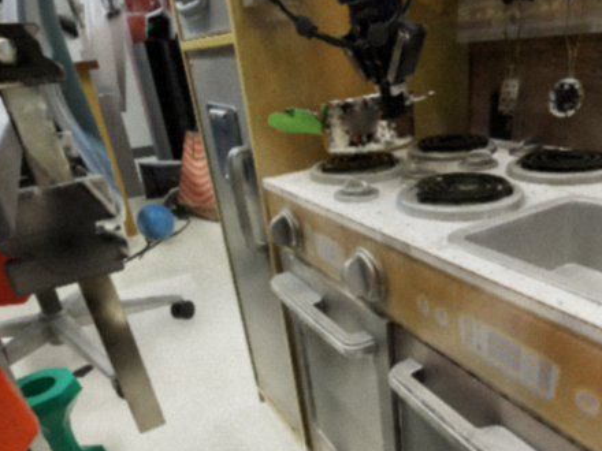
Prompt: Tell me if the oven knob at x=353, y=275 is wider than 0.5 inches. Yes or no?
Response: yes

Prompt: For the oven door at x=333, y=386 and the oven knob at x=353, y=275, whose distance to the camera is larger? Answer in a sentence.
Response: That would be the oven door.

